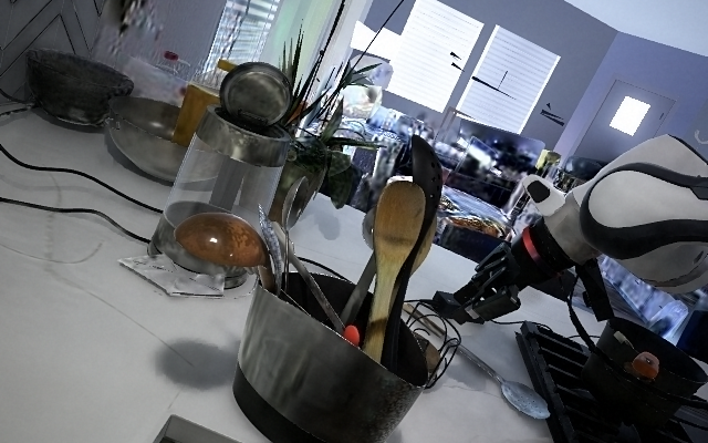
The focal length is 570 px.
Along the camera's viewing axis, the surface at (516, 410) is 87.2cm out.
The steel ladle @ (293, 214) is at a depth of 67.5cm.
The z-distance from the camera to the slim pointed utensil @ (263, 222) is 53.5cm.
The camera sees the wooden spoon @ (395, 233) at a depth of 59.5cm.
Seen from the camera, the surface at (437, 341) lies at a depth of 97.4cm.
